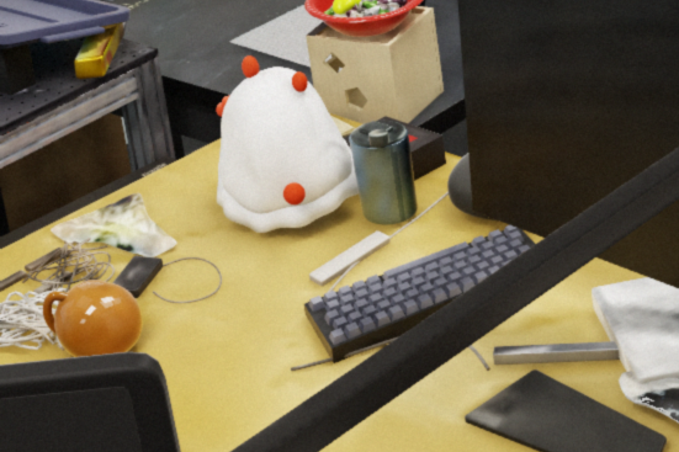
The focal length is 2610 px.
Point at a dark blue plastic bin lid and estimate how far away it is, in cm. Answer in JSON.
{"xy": [51, 21], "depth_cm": 399.1}
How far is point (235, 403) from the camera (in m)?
3.14
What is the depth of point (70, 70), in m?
3.94
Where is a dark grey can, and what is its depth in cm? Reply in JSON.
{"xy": [391, 206], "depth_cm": 348.1}
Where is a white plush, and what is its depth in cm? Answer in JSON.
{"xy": [271, 152], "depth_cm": 344.8}
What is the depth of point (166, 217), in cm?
360.0
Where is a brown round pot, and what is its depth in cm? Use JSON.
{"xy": [101, 306], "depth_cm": 323.5}
